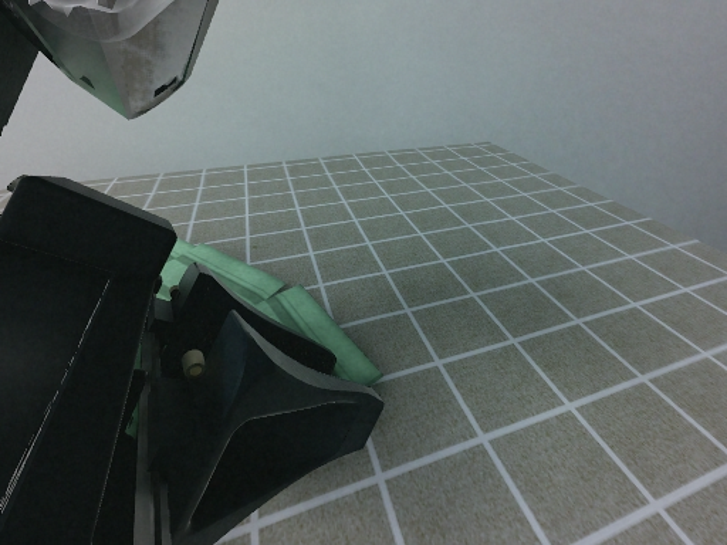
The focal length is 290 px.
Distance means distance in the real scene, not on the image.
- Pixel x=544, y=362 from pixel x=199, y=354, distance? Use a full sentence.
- Taking depth into account, pixel x=544, y=362 and pixel x=199, y=354 are 163 mm apart.
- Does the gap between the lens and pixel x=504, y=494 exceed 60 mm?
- Yes
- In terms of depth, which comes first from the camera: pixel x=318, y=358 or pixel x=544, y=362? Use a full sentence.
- Of pixel x=544, y=362 and pixel x=318, y=358, the one nearer the lens is pixel x=318, y=358.
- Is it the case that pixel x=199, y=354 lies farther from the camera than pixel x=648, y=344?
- No
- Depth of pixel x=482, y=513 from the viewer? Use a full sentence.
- Pixel x=482, y=513 sits 107 mm from the camera.
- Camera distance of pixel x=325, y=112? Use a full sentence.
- The scene depth at pixel x=325, y=112 is 369 mm.
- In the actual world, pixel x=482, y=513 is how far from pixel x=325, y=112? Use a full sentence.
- Taking depth into account, pixel x=482, y=513 and pixel x=325, y=112 are 401 mm apart.
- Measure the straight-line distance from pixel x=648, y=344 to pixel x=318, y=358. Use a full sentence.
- Taking depth into account, pixel x=648, y=344 and pixel x=318, y=358 are 184 mm apart.
